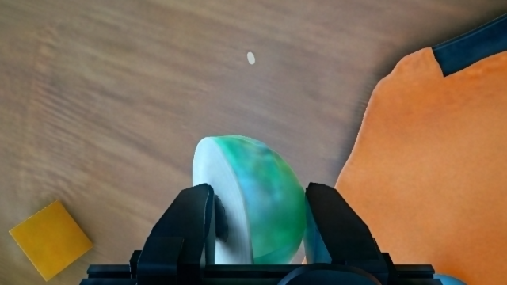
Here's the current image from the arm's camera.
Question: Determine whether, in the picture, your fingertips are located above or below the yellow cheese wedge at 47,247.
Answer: above

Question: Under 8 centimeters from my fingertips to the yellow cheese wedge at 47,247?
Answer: no

